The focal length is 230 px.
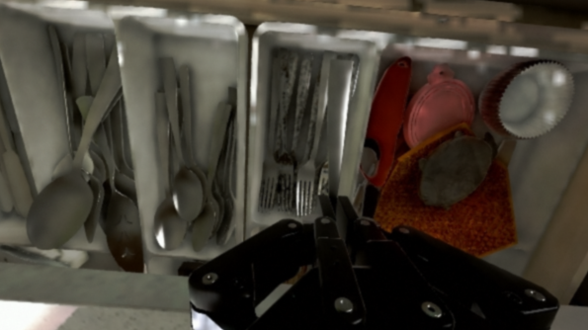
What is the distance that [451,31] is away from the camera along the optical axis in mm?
221

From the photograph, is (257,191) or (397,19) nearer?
(397,19)

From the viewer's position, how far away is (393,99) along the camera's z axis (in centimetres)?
26.0

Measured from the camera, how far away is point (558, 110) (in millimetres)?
248

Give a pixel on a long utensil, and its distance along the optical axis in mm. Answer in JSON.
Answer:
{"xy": [59, 69], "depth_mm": 262}

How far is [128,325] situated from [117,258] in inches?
5.72

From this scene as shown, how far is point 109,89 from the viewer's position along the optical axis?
0.853 ft

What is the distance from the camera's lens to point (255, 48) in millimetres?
227

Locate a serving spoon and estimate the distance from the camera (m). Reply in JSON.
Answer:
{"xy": [73, 202], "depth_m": 0.288}

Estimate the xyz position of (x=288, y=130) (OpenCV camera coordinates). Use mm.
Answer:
(-8, -43, 299)

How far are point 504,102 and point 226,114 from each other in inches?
12.47

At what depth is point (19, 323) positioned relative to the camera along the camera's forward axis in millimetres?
186

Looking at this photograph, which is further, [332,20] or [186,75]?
[186,75]

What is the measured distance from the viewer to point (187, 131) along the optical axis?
0.944 ft

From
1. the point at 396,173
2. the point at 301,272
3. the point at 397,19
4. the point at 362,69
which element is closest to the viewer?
the point at 397,19

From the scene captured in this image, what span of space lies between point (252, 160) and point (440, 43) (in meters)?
0.219

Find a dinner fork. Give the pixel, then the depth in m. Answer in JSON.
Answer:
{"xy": [306, 172], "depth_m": 0.301}

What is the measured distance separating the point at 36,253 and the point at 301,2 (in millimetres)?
460

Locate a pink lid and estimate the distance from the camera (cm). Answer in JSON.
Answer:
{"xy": [432, 103], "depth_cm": 26.5}

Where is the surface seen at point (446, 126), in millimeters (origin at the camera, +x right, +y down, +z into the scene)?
(182, -45, 281)

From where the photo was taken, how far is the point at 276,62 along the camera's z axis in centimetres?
27.3
